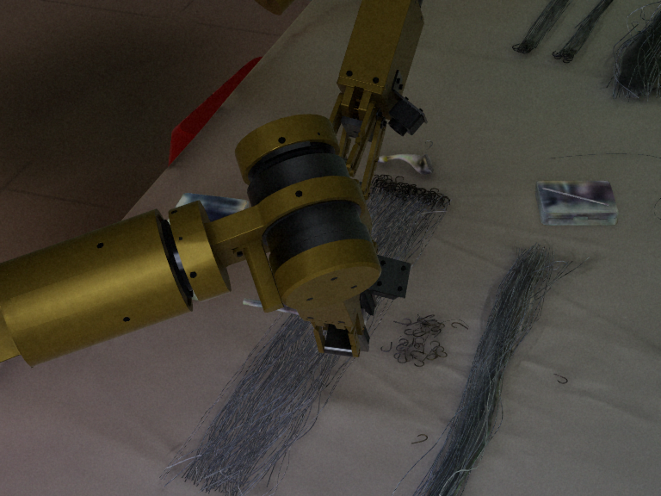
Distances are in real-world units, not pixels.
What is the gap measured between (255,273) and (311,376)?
45.7 centimetres

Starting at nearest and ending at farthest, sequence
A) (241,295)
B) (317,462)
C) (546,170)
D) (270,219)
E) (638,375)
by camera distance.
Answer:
(270,219) < (317,462) < (638,375) < (241,295) < (546,170)

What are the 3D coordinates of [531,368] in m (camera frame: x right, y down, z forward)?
(0.174, 0.104, 1.521)

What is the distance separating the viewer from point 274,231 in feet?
3.43

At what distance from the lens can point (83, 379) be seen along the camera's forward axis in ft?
4.94

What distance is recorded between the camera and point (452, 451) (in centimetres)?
141.7

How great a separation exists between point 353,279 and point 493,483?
39.8 centimetres

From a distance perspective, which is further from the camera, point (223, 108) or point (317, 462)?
point (223, 108)

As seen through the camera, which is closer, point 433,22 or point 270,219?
point 270,219

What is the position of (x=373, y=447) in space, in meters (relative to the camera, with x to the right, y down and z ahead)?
(0.035, 0.161, 1.427)

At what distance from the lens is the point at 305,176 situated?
1.04 meters

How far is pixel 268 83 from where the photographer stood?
198.9cm

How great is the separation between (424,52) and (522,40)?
0.400 ft

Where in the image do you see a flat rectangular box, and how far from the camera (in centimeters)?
(572,214), 171.5 centimeters

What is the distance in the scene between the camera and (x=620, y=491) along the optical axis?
1.38 metres

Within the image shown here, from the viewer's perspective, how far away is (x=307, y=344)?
1551mm

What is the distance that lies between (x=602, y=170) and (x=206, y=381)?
53.6 centimetres

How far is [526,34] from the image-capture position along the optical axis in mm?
2103
